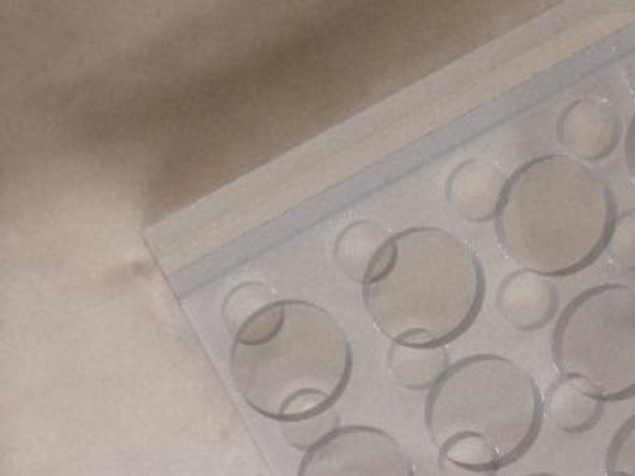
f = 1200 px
depth reading for the clear test tube rack at 495,234 = 6.0 in
depth reading for the spot at pixel 86,109 = 6.8 in
depth reading for the spot at pixel 51,364 = 6.9 in
depth reading for the spot at pixel 264,323 = 7.2 in
depth reading for the spot at pixel 307,77 = 7.0 in
depth reading for the spot at pixel 19,49 = 6.6 in
